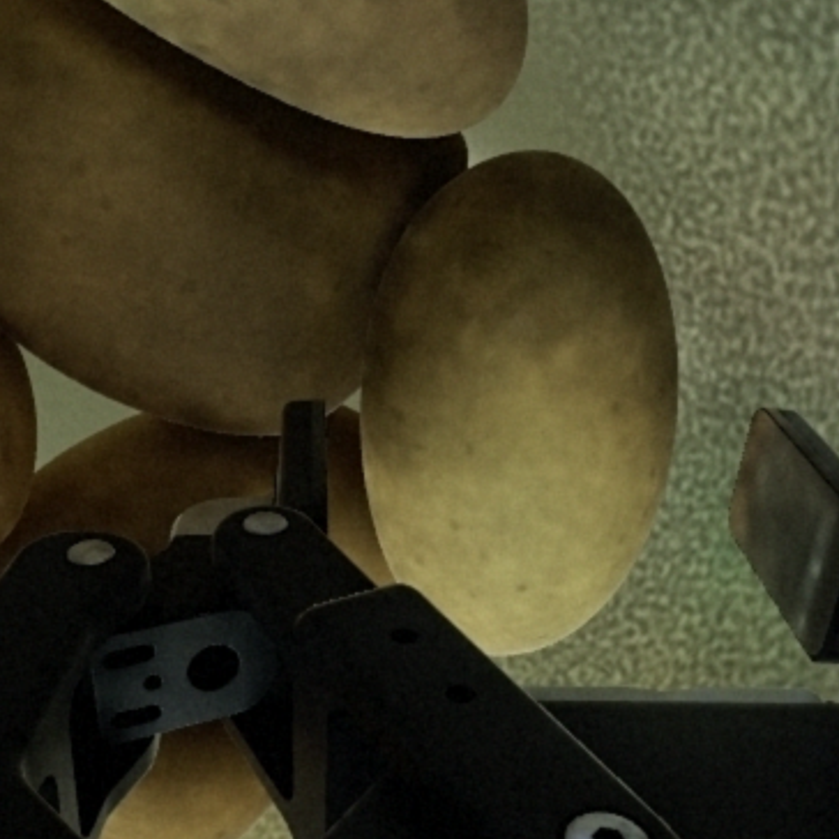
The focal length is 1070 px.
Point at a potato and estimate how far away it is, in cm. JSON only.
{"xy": [499, 526], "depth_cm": 16.5}
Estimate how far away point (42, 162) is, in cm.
14.9
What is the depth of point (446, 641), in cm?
9.3
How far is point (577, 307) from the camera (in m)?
0.15
